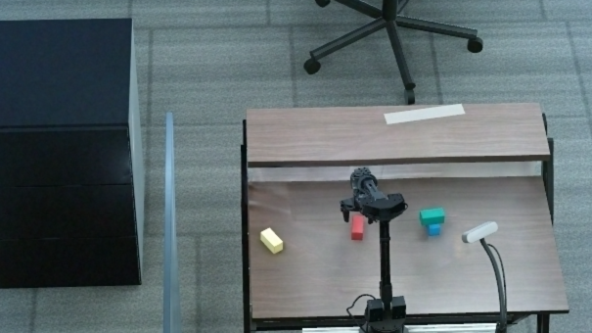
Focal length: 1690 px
[INFO] distance the spot at pixel (220, 325) to the red beam located at (360, 220): 0.88 meters
[INFO] the yellow beam located at (275, 241) / the green beam located at (425, 218) distance: 0.39 meters
[INFO] closest between the spot at pixel (99, 248) and the yellow beam located at (275, 241): the yellow beam located at (275, 241)
[INFO] camera range to the green beam located at (425, 218): 4.39 meters
